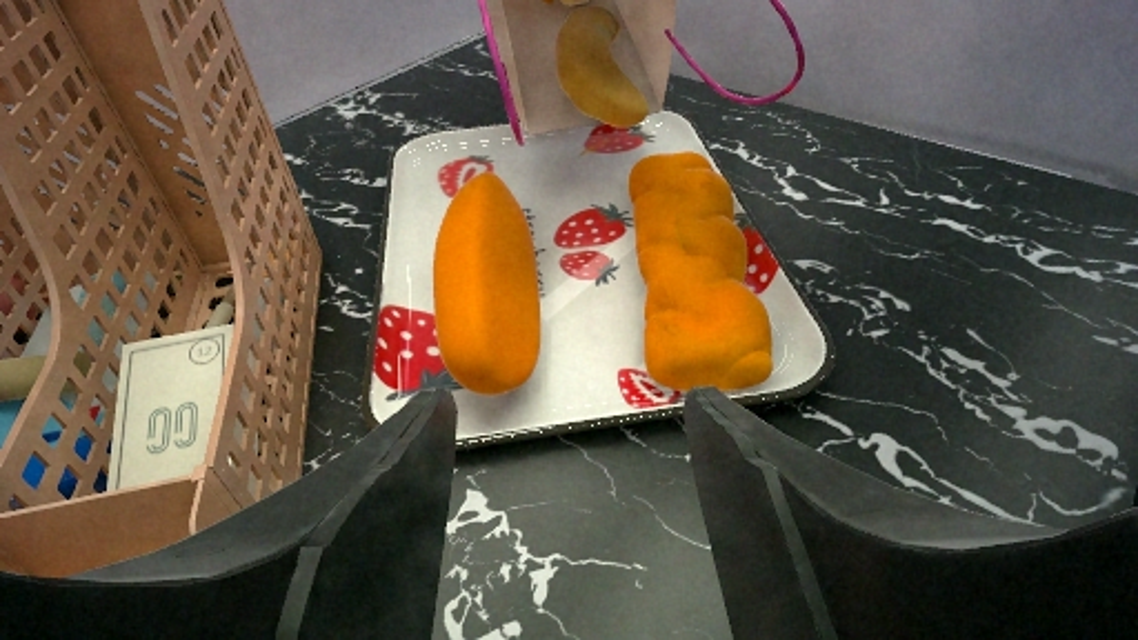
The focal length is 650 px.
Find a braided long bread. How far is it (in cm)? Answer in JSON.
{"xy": [701, 303], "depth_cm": 36.2}
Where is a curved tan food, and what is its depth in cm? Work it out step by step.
Position in the image: (592, 85)
Endpoints: (560, 82), (617, 62)
Apparent span = √((617 - 560)² + (82 - 62)²) = 60 px
True span ≈ 4.6 cm
Distance from the camera = focal length × true span / apparent span = 650 × 4.6 / 60 = 49.8 cm
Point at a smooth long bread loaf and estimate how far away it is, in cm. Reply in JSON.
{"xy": [494, 343], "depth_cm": 32.1}
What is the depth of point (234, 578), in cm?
6.1
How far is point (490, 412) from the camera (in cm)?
36.0
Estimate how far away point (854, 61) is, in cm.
60.1
